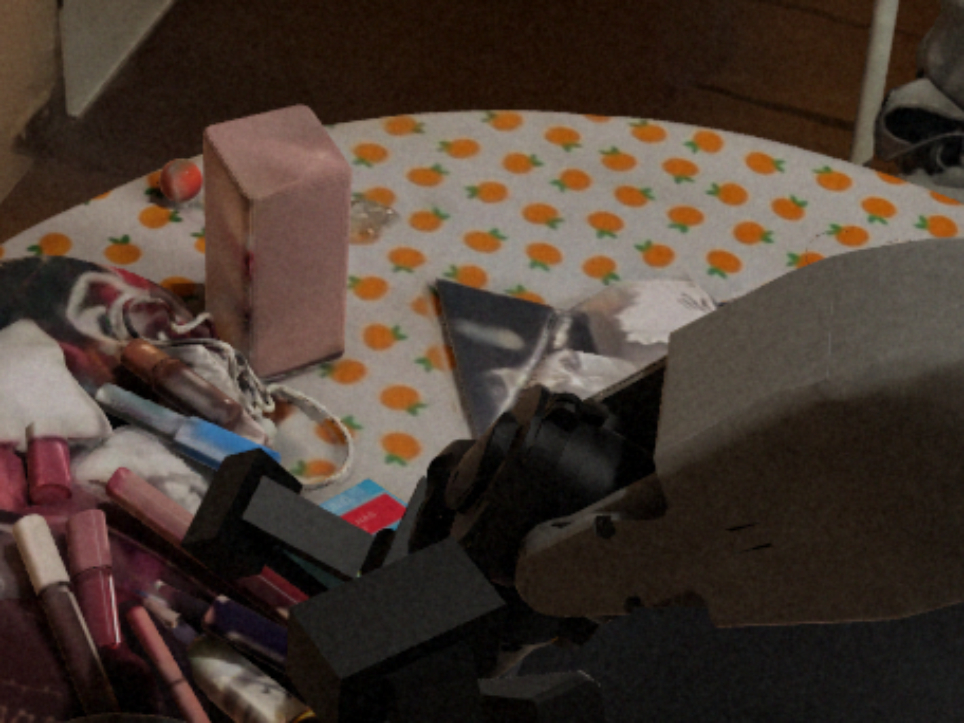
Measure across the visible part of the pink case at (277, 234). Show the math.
True size ≈ 12.9 cm
Edge pixels: (277, 110), (277, 376)
Size in the image = 376 - 110 = 266 px
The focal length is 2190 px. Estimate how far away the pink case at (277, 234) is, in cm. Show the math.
Distance = focal length · true size / size in the image = 2190 · 12.9 / 266 = 106.2 cm
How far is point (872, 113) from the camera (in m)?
1.726
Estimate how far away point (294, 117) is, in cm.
102.2
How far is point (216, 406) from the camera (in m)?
0.978
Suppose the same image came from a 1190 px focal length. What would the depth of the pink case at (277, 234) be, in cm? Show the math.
Distance = focal length · true size / size in the image = 1190 · 12.9 / 266 = 57.7 cm
